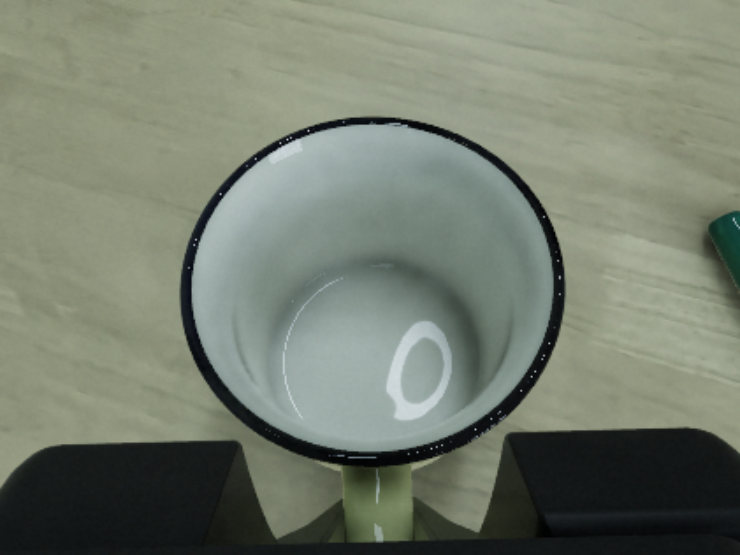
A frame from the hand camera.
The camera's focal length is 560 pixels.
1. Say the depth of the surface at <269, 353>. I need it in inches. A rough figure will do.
8
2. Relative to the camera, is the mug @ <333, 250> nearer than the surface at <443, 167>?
no
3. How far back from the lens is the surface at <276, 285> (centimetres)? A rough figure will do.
20
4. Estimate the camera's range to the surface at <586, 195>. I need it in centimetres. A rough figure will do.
24
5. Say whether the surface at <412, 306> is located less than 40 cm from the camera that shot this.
yes
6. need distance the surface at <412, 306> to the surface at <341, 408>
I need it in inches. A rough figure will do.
2
